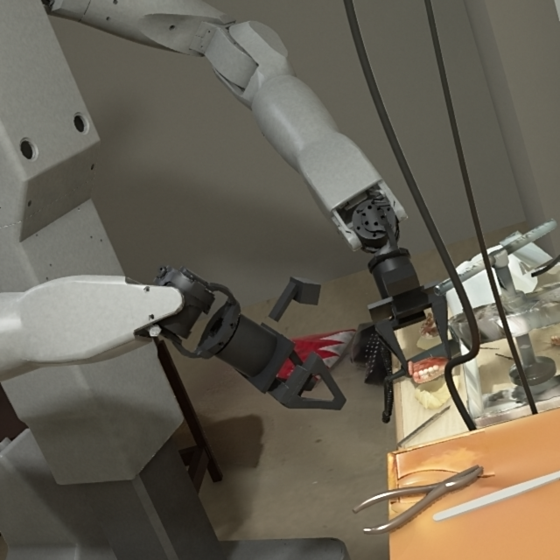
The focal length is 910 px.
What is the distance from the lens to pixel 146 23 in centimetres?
145.9

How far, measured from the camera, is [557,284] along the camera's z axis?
109.3 cm

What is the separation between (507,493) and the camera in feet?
2.509

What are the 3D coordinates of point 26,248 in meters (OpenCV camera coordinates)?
(-0.342, -0.042, 1.222)

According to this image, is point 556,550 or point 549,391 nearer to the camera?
point 556,550

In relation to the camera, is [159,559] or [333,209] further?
[159,559]

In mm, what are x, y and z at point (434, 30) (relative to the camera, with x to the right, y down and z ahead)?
(131, -212, 768)

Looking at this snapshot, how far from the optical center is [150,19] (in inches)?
57.38

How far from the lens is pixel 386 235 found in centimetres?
126.6

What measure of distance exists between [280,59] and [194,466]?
131.7cm

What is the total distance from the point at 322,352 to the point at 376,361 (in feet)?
1.048

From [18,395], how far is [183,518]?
33.1 cm

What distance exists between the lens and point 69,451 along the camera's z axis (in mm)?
1359

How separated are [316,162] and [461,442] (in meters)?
0.581

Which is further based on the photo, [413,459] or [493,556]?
[413,459]

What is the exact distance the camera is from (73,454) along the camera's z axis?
53.52 inches

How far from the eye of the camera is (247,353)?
39.54 inches
